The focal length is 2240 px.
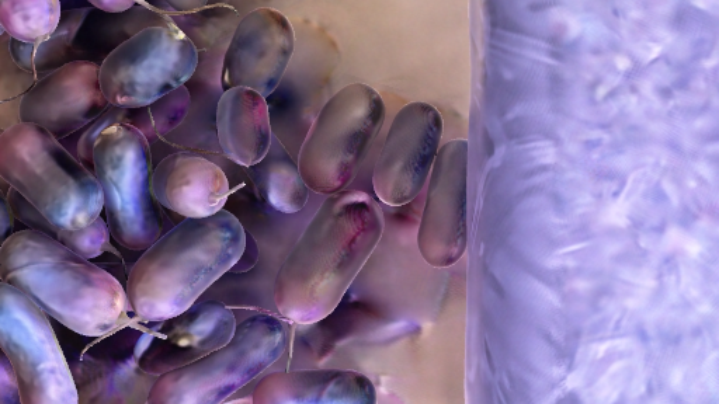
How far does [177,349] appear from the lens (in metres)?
2.37

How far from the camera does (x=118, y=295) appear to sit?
233.0 cm

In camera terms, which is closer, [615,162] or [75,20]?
[615,162]

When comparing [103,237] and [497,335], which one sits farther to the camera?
[103,237]

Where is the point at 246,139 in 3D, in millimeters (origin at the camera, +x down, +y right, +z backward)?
(-65, -118, -2339)

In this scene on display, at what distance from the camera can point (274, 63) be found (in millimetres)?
2389

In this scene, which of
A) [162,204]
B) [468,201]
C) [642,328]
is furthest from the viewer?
[162,204]

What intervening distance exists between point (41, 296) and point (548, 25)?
62.2 cm

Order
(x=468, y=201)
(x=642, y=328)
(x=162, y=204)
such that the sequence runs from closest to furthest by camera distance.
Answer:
1. (x=642, y=328)
2. (x=468, y=201)
3. (x=162, y=204)

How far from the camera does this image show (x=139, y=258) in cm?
234.0

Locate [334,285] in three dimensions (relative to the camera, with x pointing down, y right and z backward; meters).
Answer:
(0.089, -0.026, -2.378)

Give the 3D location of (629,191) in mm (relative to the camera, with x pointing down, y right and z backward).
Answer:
(-10, 247, -2052)

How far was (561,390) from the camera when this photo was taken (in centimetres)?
202.5

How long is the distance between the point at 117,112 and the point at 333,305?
308 mm

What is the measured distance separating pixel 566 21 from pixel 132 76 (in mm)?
501

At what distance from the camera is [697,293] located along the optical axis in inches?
80.52

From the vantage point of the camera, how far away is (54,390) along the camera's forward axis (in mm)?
2325

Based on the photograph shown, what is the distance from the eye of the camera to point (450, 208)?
2394 millimetres

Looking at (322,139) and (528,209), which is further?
(322,139)

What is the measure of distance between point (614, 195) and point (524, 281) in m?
0.11

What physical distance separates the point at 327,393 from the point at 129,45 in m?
0.42

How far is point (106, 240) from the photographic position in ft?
7.81

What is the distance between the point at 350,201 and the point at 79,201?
286 mm
